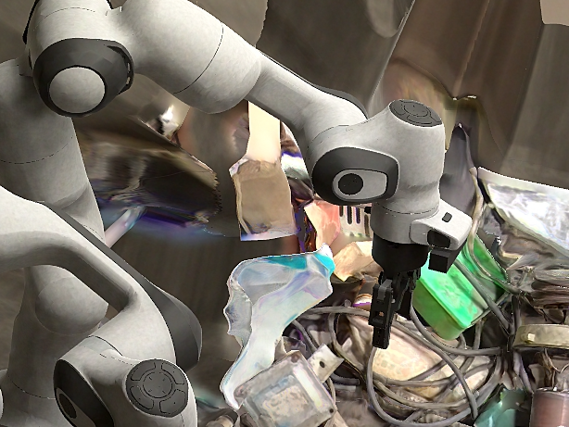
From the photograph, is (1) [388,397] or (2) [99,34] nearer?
(2) [99,34]

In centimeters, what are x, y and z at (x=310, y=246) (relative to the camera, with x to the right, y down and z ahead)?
(3.8, 4.8, 414.2)

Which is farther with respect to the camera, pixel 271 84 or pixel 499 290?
pixel 499 290

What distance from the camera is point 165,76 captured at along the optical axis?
3.579 m

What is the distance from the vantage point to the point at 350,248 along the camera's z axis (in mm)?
4086

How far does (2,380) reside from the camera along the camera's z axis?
3.905 metres

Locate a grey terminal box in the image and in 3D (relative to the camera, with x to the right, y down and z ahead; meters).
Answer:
(278, 391), at (-0.008, 0.248, 4.045)

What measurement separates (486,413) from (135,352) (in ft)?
3.261

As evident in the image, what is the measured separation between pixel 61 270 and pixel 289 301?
448mm

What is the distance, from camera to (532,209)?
426.1 cm

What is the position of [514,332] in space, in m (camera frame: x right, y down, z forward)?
(0.331, 0.170, 4.152)

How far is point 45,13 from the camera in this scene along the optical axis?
3578 millimetres

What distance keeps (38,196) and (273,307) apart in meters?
0.498

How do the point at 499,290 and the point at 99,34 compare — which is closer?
the point at 99,34

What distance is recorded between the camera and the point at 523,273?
13.696 ft

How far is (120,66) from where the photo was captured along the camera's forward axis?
352.7 centimetres

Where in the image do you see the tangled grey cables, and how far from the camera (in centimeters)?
(498, 372), 414.9 centimeters

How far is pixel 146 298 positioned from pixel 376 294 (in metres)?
0.601

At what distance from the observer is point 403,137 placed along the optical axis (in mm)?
3692
